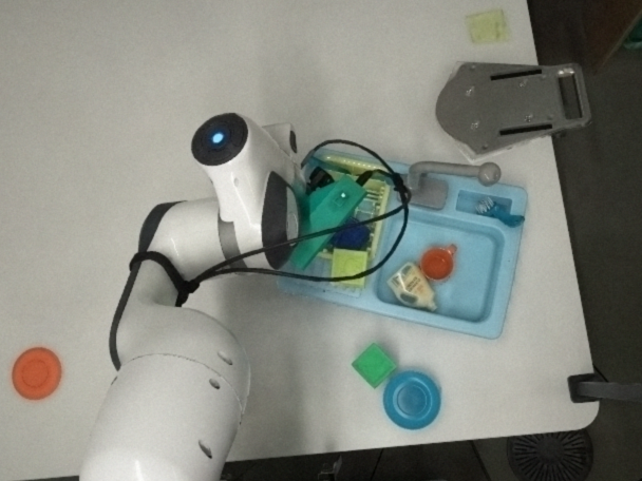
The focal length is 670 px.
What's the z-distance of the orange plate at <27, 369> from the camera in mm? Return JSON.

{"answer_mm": 1269}

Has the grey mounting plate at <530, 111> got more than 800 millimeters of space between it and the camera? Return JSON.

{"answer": true}

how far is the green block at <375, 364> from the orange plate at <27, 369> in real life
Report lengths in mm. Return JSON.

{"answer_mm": 662}

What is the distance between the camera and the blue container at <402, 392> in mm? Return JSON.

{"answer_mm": 1161}

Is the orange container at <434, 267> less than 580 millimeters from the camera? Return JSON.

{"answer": false}

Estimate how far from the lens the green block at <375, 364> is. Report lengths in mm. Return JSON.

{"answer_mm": 1113}

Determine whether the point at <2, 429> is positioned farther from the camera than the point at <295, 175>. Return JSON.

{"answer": true}

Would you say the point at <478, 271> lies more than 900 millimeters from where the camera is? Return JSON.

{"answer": true}

